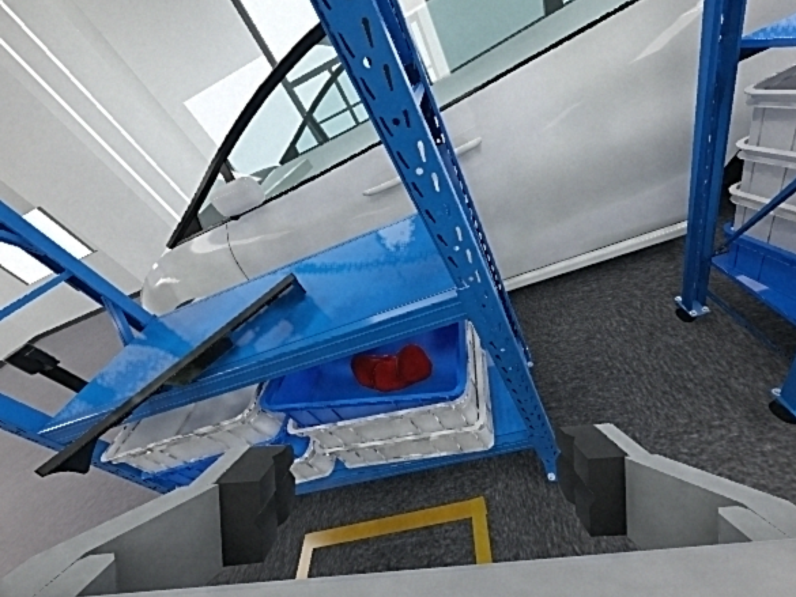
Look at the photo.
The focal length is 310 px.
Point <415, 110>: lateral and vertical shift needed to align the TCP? Left 0.008 m, up 0.236 m.
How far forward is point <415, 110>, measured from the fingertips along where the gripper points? Approximately 0.271 m.
